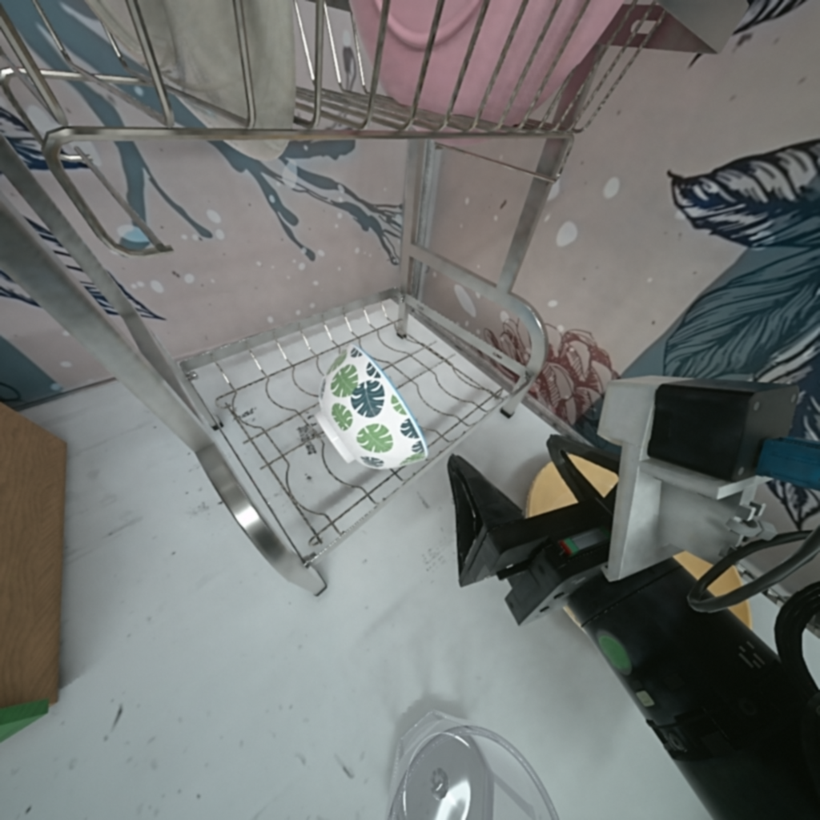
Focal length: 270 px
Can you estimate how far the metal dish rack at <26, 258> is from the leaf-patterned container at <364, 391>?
approximately 13.9 cm
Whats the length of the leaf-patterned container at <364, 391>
approximately 9.6 cm
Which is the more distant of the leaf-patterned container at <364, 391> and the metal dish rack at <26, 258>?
the leaf-patterned container
